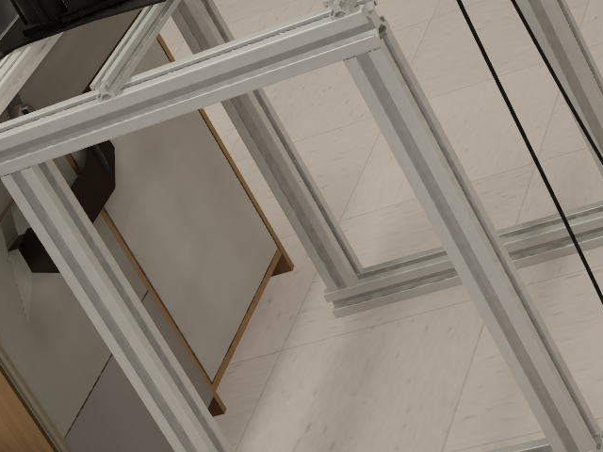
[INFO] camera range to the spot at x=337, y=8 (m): 1.8
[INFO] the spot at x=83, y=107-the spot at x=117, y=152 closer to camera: spot at x=83, y=107
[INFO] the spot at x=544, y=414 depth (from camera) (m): 2.0
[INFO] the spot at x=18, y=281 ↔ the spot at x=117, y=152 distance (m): 0.3
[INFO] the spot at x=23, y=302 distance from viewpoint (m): 2.2
